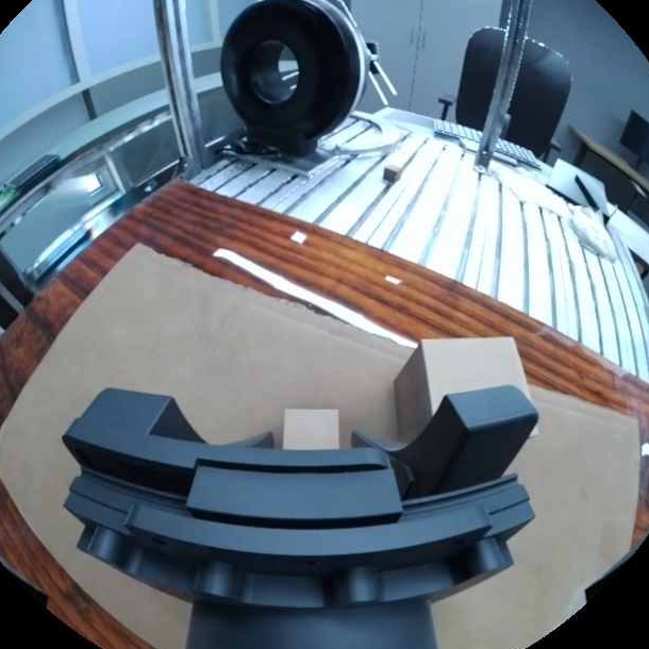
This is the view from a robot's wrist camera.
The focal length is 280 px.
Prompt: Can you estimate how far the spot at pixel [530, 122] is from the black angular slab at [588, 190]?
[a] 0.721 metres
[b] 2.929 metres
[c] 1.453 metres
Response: [a]

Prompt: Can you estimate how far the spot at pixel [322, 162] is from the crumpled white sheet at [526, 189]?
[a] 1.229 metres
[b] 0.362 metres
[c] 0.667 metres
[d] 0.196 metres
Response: [b]

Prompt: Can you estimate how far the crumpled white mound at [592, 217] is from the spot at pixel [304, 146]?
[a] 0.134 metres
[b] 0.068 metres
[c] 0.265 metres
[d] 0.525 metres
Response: [d]

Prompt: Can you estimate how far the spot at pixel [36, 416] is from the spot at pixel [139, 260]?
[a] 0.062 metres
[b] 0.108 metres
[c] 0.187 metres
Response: [c]

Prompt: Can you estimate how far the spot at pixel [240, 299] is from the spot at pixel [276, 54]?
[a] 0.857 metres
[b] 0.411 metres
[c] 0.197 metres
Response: [b]

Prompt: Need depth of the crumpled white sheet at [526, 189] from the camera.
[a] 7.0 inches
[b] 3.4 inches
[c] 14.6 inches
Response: [c]

